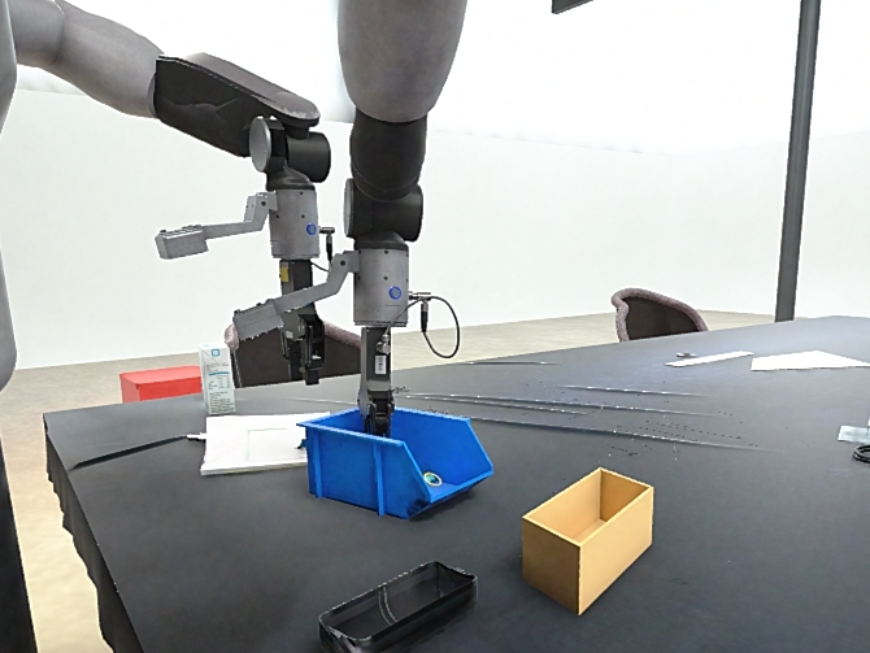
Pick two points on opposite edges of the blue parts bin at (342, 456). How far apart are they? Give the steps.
Physical size ≈ 18.5 cm
Edge pixels: (307, 477), (480, 444)
Size in pixels = √((480 − 307)² + (477 − 444)²) = 176 px
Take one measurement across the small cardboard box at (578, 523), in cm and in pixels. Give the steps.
Physical size ≈ 7.9 cm
Edge pixels: (553, 498), (624, 569)
Size in pixels = √((624 − 553)² + (569 − 498)²) = 100 px
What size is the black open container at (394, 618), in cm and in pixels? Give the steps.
Physical size ≈ 11.5 cm
Edge pixels: (326, 652), (476, 577)
Size in pixels = √((476 − 326)² + (652 − 577)²) = 168 px
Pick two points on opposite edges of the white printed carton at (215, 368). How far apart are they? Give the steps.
Physical size ≈ 11.3 cm
Edge pixels: (213, 342), (220, 413)
Size in pixels = √((220 − 213)² + (413 − 342)²) = 71 px
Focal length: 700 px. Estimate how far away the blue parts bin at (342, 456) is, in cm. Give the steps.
Depth = focal length × physical size / size in pixels = 700 × 18.5 / 176 = 73.6 cm
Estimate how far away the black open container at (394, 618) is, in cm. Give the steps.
Depth = focal length × physical size / size in pixels = 700 × 11.5 / 168 = 47.9 cm
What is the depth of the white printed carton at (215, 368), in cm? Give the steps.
Depth = focal length × physical size / size in pixels = 700 × 11.3 / 71 = 111.4 cm
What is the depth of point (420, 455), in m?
0.772
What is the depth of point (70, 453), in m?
0.901
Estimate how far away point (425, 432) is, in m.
0.761
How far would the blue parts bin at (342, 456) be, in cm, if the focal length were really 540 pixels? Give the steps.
Depth = focal length × physical size / size in pixels = 540 × 18.5 / 176 = 56.8 cm
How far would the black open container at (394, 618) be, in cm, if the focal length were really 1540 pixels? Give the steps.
Depth = focal length × physical size / size in pixels = 1540 × 11.5 / 168 = 105.4 cm
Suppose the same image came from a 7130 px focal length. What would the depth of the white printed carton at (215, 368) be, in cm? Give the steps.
Depth = focal length × physical size / size in pixels = 7130 × 11.3 / 71 = 1134.8 cm
